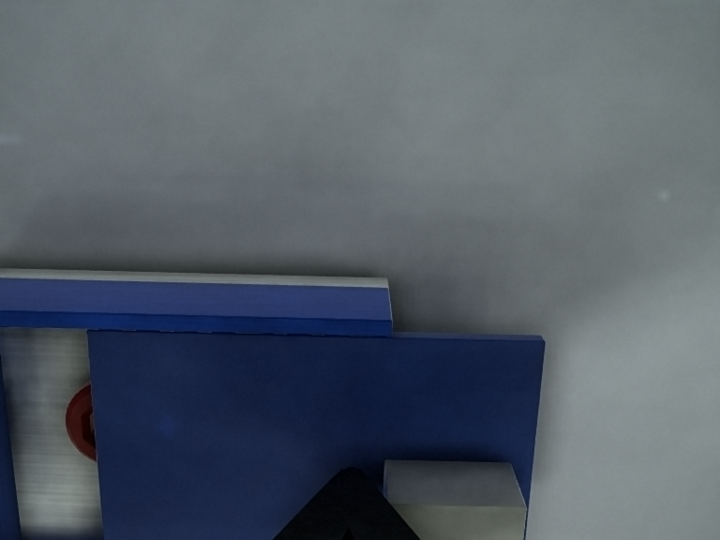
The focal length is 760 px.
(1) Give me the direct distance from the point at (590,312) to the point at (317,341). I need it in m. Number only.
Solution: 0.057
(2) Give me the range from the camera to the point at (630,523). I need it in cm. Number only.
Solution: 16.3
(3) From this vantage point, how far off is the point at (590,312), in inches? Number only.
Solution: 5.9
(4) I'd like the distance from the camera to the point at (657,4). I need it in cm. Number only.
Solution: 13.3
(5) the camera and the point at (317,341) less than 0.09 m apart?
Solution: no
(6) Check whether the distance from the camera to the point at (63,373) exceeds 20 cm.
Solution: no
